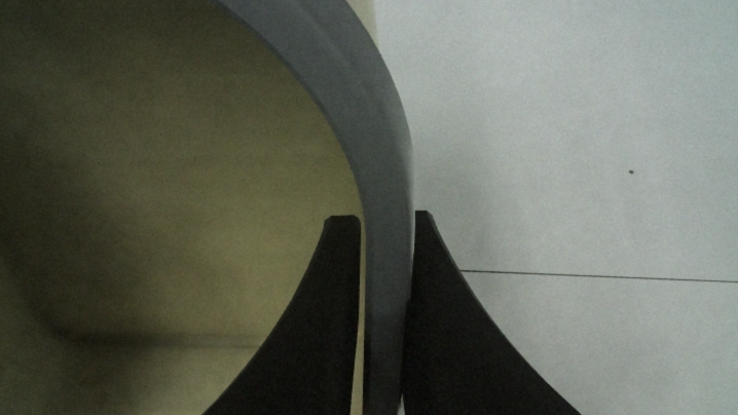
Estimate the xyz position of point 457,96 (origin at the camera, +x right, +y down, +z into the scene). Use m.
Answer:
(0.078, -0.098, 0.580)

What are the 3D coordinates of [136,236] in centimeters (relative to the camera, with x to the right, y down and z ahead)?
(-13.5, 1.7, 38.1)

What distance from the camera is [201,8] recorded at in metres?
0.29

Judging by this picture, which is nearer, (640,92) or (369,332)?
(369,332)

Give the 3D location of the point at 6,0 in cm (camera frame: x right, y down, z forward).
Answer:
(-16.1, -9.2, 29.1)

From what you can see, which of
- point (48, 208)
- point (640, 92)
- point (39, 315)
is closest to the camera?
point (48, 208)

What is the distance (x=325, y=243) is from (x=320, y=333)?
0.03m

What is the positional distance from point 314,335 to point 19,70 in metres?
0.28

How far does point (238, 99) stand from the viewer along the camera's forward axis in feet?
1.05

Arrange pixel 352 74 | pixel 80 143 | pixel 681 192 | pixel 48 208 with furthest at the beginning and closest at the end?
pixel 681 192 > pixel 48 208 > pixel 80 143 > pixel 352 74

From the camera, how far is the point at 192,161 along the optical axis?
0.34m

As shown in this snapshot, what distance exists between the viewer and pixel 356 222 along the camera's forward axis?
0.416 feet

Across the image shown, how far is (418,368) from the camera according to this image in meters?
0.10

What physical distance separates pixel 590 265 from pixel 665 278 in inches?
2.09

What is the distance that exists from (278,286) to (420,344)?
1.017 ft

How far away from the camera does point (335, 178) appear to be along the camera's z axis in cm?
34.9

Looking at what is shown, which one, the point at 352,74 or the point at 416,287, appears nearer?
the point at 352,74

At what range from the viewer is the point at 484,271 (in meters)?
0.48

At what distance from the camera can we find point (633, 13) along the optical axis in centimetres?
64.6

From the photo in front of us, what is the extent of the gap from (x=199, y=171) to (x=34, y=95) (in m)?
0.09

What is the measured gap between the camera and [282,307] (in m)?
0.42

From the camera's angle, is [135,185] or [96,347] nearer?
[135,185]
